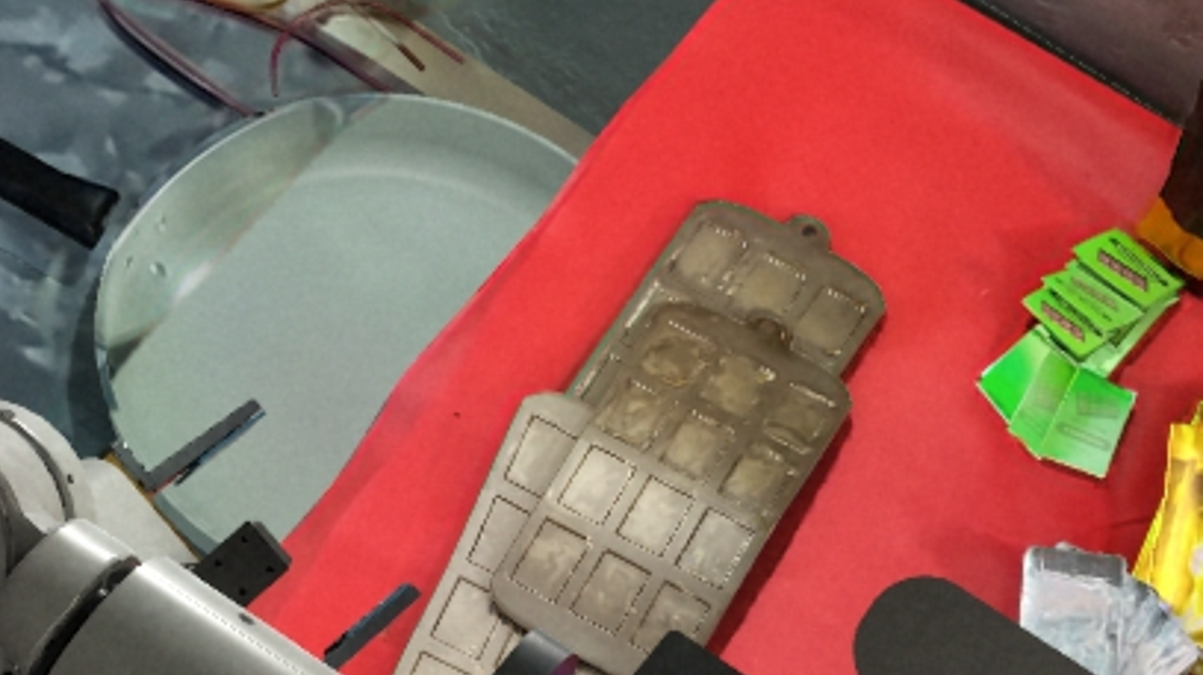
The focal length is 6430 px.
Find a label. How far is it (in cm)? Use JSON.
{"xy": [1130, 269], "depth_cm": 314.3}
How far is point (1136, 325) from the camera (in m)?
3.140
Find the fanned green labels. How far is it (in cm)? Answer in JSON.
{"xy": [1033, 378], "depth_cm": 312.0}
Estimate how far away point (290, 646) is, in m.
2.149
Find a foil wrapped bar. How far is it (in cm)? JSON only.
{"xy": [1166, 658], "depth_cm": 302.7}
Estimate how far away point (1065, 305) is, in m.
3.132
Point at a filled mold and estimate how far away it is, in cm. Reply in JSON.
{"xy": [608, 517], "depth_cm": 303.3}
